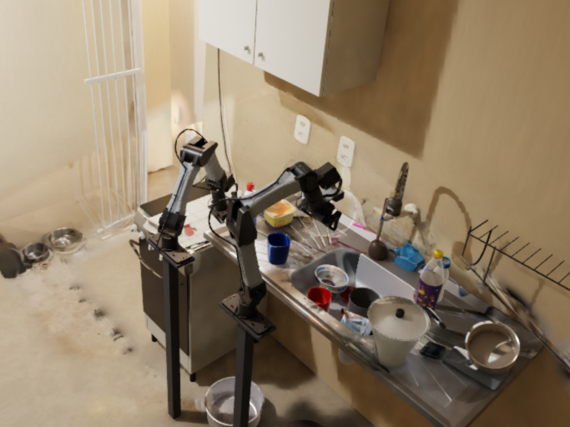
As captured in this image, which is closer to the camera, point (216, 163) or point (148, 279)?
point (216, 163)

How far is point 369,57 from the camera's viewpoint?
7.022ft

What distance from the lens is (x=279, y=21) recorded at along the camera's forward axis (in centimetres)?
206.8

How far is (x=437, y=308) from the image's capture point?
7.112 feet

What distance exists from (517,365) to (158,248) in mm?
1334

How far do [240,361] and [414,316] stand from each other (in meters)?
0.659

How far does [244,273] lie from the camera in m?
1.922

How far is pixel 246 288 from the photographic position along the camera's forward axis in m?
1.960

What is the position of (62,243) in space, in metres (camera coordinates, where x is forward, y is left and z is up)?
(3.851, 1.409, -0.192)

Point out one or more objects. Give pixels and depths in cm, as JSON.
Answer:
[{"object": "purple label juice bottle", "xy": [432, 282], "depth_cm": 200.7}, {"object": "blue cup", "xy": [281, 254], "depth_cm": 226.2}, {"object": "lidded pot", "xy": [409, 321], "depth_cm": 185.0}, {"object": "steel pot", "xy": [492, 354], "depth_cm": 194.3}]

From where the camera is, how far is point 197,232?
2.629 metres

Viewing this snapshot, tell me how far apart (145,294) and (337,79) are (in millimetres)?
1552

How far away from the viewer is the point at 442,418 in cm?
177.2

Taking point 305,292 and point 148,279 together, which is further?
point 148,279

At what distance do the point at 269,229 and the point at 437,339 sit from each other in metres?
0.817

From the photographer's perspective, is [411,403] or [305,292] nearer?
[411,403]

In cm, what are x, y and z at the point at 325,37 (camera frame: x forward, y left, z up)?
(193.7, -13.3, 57.2)

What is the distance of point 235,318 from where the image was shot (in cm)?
203.9
